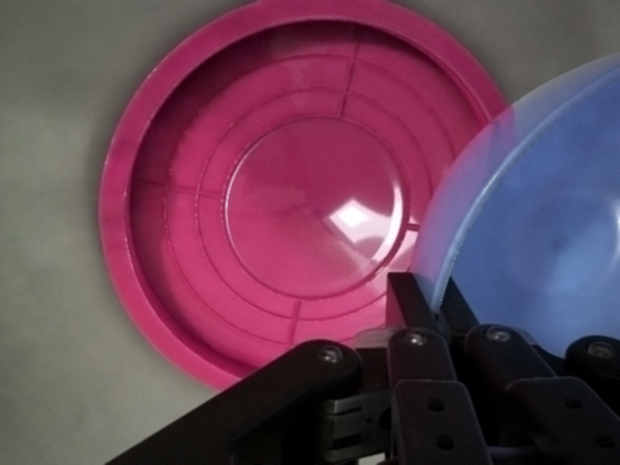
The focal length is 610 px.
Tell me the distance between the camera and the spot at <491, 52>. (in inches) Use a full sentence. Answer: The range from the camera to the spot at <491, 52> is 10.0in.
Are the camera and the spot at <343, 167> less than 4.7in apart? Answer: no
If I drew a straight line from the spot at <5, 249> to the spot at <535, 11>, how long would it be? (in inches) Use a full sentence. Answer: The actual distance between the spot at <5, 249> and the spot at <535, 11> is close to 9.4in.
camera to the spot at <161, 36> distance pls
(in inches) Use a full sentence. Answer: Seen from the camera, the spot at <161, 36> lies at a depth of 9.1in.
From the camera, how far is the spot at <350, 279>? (in inches) Use a full sentence. Answer: The distance between the lens and the spot at <350, 279> is 10.8in.
The spot at <343, 167> and the spot at <161, 36>: distance? (in inches) Use a full sentence. Answer: The spot at <343, 167> and the spot at <161, 36> are 3.5in apart.
So how far away from us is the spot at <535, 11> in this picture? (in inches) Use a full sentence. Answer: The image puts the spot at <535, 11> at a depth of 9.9in.
